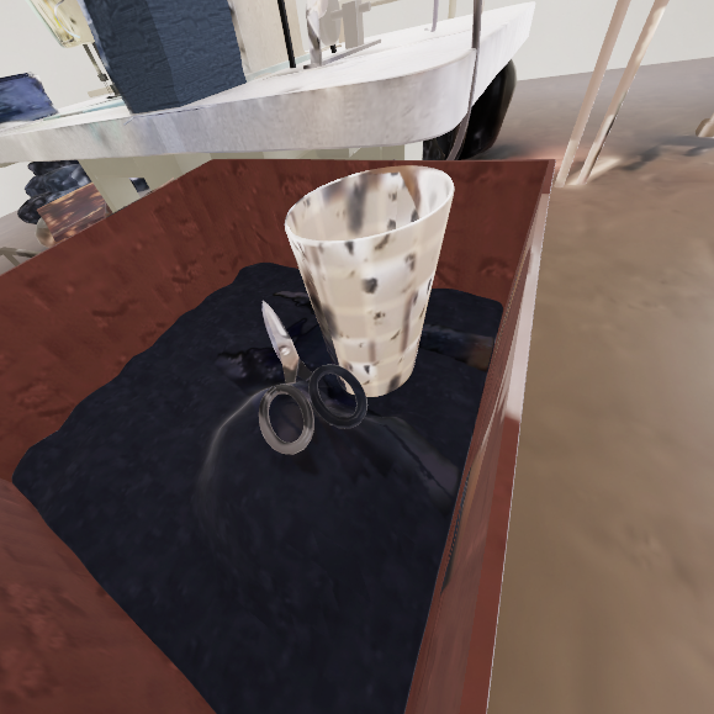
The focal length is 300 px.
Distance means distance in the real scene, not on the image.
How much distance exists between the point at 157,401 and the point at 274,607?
208mm

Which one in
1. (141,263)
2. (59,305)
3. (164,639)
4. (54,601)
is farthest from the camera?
(141,263)

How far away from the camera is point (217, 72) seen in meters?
0.27

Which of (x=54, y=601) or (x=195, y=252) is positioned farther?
(x=195, y=252)

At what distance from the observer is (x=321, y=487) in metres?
0.17

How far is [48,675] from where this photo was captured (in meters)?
0.11

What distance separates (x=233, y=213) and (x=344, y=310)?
0.32 meters

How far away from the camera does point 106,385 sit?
0.961 feet

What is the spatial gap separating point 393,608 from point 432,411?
122 mm

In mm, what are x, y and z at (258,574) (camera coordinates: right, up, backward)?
(-55, -115, -168)

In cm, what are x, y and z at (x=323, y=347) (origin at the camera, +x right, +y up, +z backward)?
(-3.7, 1.3, -30.9)

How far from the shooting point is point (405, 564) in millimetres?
183

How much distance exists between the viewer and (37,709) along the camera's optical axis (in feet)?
0.32

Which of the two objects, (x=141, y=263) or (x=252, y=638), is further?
(x=141, y=263)

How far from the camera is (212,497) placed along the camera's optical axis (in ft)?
0.60

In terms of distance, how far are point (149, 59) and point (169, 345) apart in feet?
0.88

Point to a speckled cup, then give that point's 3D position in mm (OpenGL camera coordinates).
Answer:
[375,316], at (9, 25, -178)

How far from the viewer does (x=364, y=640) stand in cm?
16.9

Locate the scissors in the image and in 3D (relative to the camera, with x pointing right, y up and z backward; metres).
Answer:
(287, 359), at (-0.051, 0.000, -0.213)
